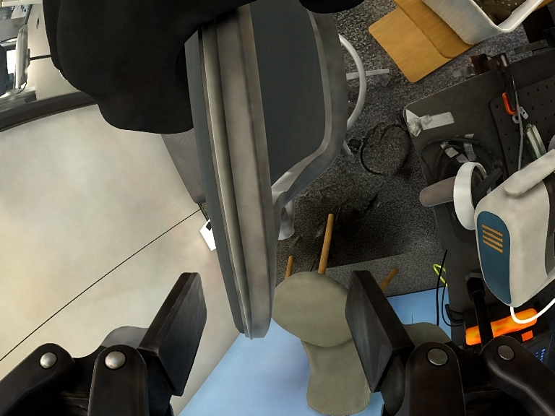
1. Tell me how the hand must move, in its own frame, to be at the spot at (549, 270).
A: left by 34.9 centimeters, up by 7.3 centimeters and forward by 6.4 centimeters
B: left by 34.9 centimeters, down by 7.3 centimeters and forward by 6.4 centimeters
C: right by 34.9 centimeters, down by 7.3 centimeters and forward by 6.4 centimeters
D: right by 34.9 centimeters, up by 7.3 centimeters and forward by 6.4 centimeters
C
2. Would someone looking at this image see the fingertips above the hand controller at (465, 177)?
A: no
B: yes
A
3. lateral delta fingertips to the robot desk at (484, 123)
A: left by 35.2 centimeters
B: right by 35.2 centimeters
B
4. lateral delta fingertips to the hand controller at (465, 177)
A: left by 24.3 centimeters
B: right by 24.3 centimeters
B
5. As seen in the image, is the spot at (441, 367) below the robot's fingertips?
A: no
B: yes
B
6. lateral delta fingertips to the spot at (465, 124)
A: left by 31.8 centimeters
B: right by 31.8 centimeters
B
